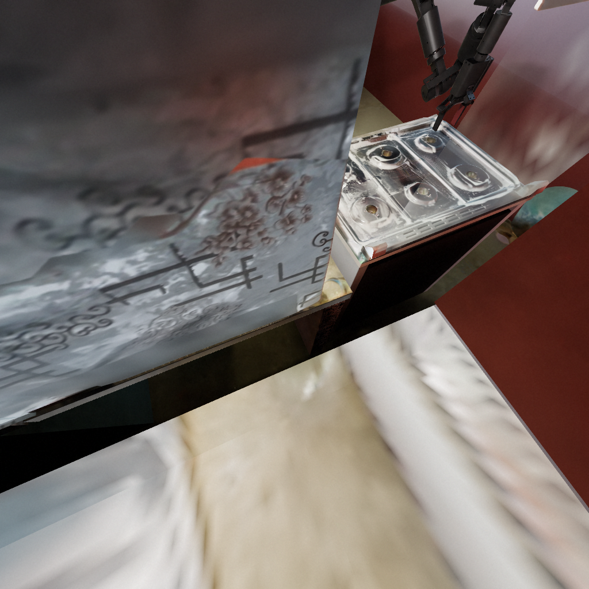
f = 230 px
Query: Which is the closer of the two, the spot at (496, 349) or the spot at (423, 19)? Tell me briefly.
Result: The spot at (423, 19), it seems.
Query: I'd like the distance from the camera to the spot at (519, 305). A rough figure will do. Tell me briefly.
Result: Maybe 118cm.
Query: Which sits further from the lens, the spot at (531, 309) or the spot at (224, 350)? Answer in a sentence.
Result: That's the spot at (224, 350).
